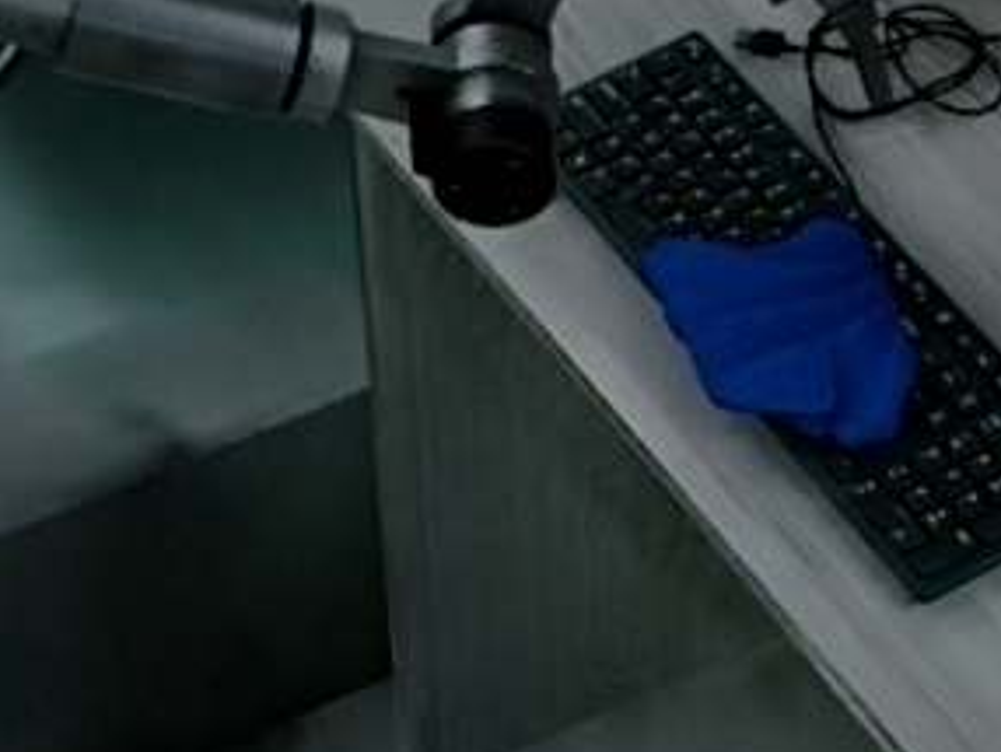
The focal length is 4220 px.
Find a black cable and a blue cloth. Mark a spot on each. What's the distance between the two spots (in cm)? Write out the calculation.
Black cable: at (890, 19), depth ≈ 250.1 cm
Blue cloth: at (834, 348), depth ≈ 227.7 cm
Difference in the image plane ≈ 21.3 cm
Depth difference = 250.1 − 227.7 = 22.4 cm
Distance = √(difference in the image plane² + depth difference²) = √(21.3² + 22.4²) = 30.9 cm
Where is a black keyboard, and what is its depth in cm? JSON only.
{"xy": [677, 159], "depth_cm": 241.9}
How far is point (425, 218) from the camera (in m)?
2.702
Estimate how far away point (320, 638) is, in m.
3.093
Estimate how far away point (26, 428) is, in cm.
293.2
